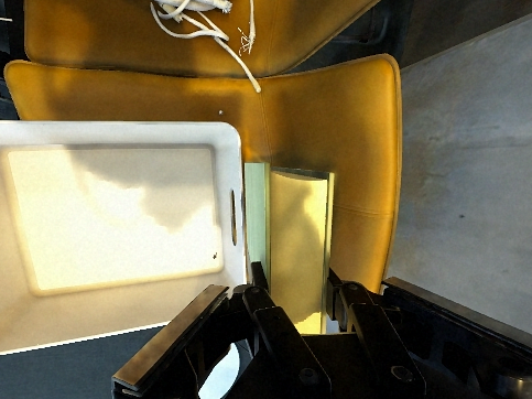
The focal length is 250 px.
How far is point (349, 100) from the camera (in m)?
0.298
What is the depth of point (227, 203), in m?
0.448
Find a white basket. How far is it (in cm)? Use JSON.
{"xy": [64, 275], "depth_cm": 46.8}
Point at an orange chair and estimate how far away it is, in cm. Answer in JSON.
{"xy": [127, 31], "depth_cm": 41.0}
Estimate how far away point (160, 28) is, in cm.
42.5
